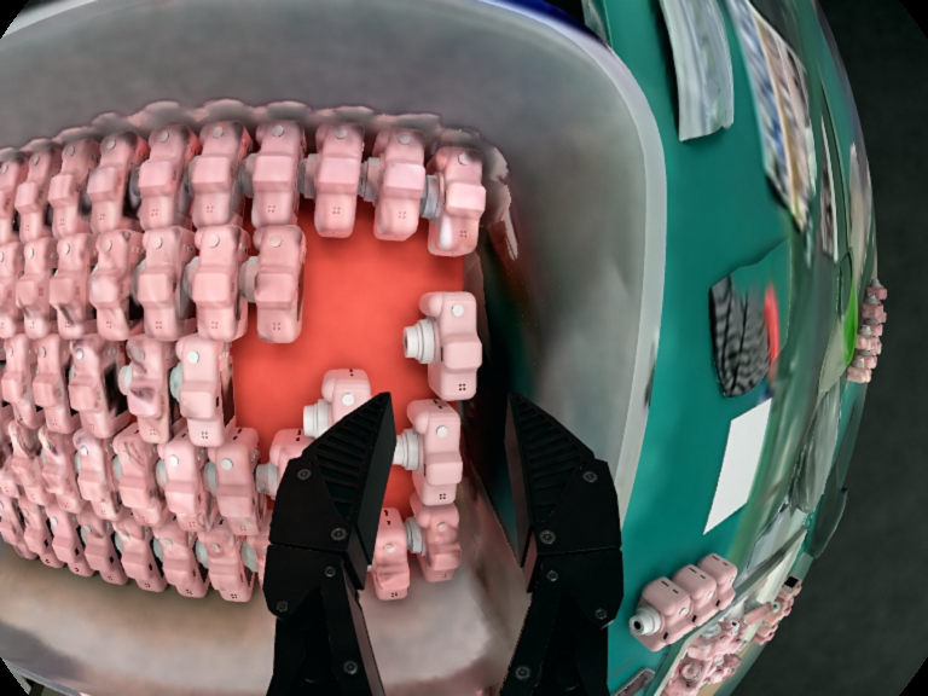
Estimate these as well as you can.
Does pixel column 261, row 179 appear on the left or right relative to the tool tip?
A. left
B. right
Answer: A.
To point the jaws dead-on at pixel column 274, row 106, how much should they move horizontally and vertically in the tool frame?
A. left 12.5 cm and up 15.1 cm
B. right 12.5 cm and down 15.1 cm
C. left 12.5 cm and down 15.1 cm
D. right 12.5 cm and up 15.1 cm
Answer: A.
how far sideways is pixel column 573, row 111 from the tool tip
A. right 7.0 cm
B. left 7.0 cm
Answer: A.
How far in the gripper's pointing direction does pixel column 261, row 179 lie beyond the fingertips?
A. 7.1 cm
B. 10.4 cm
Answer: B.
